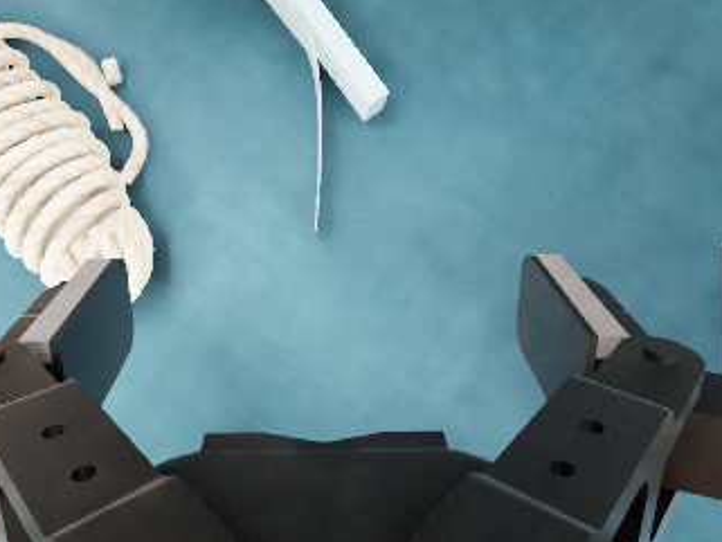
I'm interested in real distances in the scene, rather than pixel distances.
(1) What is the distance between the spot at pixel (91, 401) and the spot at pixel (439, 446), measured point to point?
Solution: 4.3 cm
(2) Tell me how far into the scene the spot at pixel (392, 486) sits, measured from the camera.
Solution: 7.8 cm
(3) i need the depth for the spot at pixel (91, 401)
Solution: 8.1 cm
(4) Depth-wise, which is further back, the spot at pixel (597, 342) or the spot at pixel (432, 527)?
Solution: The spot at pixel (597, 342)
